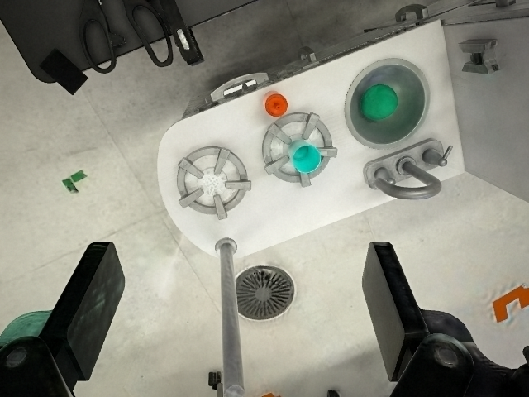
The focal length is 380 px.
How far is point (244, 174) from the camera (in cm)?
71.4
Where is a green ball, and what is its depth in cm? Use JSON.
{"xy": [377, 101], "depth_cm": 70.9}
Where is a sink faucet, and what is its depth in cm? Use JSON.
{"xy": [436, 187], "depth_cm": 60.8}
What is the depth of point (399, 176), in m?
0.751
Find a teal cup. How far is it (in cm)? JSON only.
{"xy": [307, 160], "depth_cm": 69.6}
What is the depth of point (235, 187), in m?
0.706
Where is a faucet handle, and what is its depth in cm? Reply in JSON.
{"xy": [429, 159], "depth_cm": 72.0}
